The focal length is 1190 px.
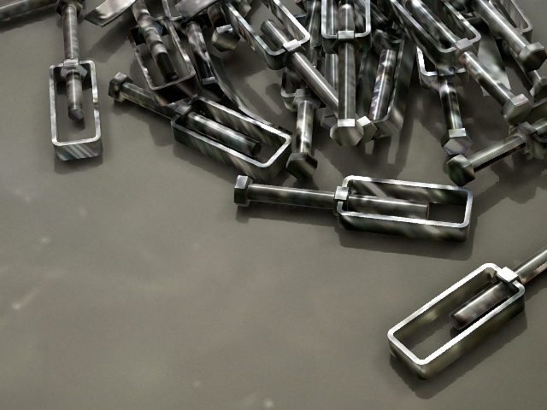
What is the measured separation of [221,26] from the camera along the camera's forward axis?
74.4 cm

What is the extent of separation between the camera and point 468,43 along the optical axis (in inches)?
27.22

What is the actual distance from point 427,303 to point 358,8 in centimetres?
21.5

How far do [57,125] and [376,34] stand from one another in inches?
8.04

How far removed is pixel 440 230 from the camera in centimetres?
64.8

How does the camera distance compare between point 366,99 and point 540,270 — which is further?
point 366,99

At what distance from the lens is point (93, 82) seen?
0.746 meters

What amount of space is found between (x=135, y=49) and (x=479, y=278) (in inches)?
10.53

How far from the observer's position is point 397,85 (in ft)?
2.282

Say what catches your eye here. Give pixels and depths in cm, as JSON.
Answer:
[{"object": "metal clamp", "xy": [84, 69], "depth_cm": 76.0}]

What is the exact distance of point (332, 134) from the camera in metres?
0.663

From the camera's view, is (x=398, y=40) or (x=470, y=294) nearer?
(x=470, y=294)

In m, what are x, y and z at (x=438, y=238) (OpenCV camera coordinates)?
(0.091, 0.019, 0.654)

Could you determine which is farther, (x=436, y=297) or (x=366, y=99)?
(x=366, y=99)

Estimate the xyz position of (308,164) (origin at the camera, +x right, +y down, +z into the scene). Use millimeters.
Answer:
(20, -23, 680)

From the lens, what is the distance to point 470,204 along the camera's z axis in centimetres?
65.3

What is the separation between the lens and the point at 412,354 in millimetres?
595

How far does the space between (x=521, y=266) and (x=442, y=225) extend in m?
0.048
